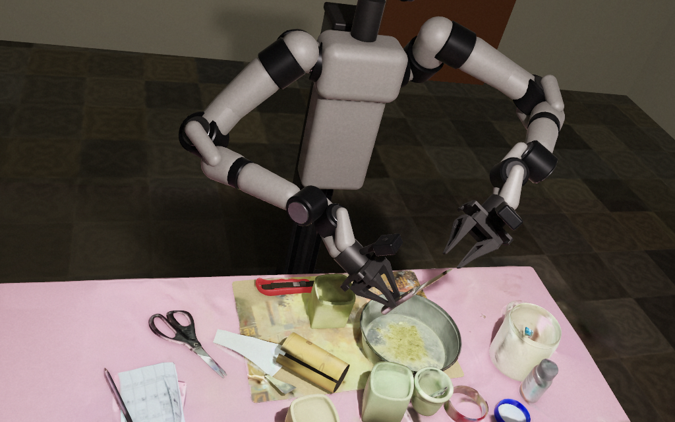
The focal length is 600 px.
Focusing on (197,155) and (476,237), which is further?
(197,155)

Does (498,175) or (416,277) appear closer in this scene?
(498,175)

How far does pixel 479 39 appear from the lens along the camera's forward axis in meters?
1.323

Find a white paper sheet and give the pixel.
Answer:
[262, 356]

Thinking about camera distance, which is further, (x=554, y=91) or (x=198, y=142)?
(x=554, y=91)

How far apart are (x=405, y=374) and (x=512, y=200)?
1.334ft

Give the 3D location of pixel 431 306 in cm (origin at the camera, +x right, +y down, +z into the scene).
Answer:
(22.0, 22.5, 141.6)

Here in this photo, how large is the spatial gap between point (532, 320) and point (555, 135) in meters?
0.444

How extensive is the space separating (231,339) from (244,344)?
0.104 feet

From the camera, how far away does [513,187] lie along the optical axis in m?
1.088

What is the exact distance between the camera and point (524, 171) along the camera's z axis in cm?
110.4

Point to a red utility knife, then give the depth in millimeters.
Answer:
(273, 289), 1404 millimeters

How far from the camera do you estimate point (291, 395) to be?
1.215m

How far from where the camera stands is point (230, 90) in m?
1.229

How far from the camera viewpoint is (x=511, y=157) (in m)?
1.121

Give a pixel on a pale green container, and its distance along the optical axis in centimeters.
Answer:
(384, 394), 116.2 centimeters

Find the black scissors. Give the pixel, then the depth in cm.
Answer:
(186, 337), 126.7 cm

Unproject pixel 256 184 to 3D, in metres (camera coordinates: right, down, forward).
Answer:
(-0.157, -0.051, 1.174)

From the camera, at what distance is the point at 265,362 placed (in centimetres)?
126.0

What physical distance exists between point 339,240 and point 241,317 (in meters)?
0.350

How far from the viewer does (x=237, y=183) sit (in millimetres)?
1199
